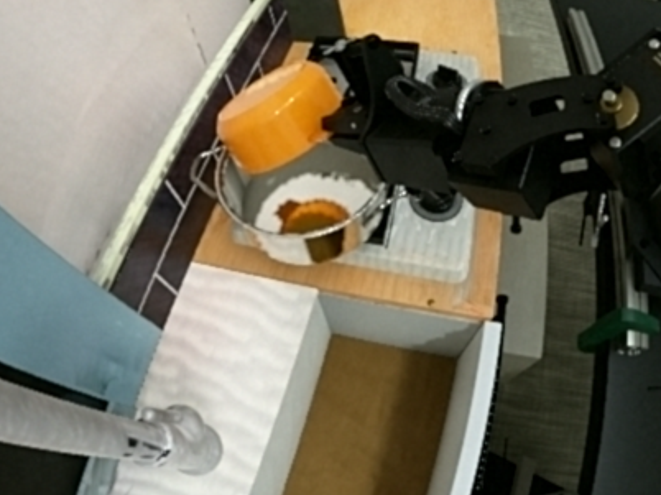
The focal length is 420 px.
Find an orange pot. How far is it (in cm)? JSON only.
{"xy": [278, 117], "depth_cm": 25.3}
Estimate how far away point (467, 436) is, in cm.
28.7
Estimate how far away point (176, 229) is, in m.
0.384
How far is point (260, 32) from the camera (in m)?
0.466
